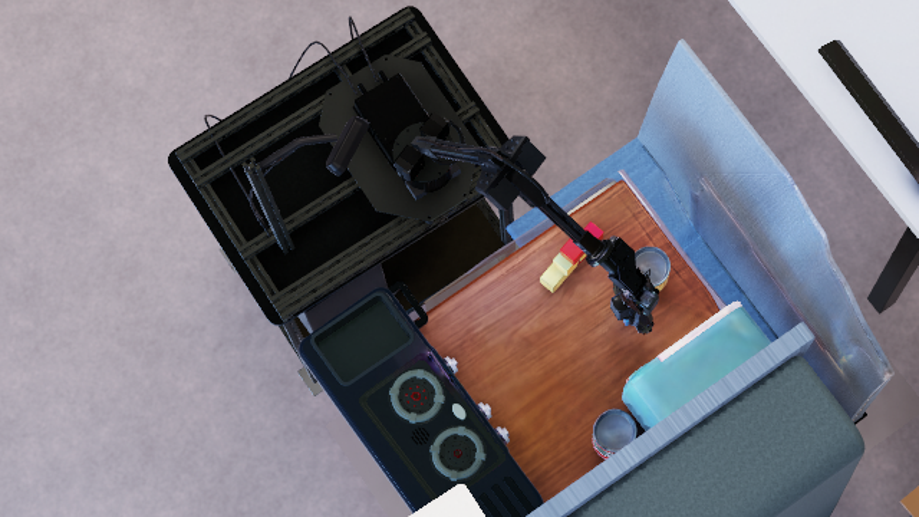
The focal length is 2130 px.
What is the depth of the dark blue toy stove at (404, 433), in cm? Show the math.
Physical span ≈ 18.2 cm
Opposite edges: (371, 457), (466, 390)
Apparent span = √((466 − 371)² + (457 − 390)²) = 116 px
Depth = focal length × physical span ÷ apparent span = 2130 × 18.2 ÷ 116 = 334.2 cm
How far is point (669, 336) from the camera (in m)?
3.41
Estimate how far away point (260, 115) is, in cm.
354.5
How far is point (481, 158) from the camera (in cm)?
314.6
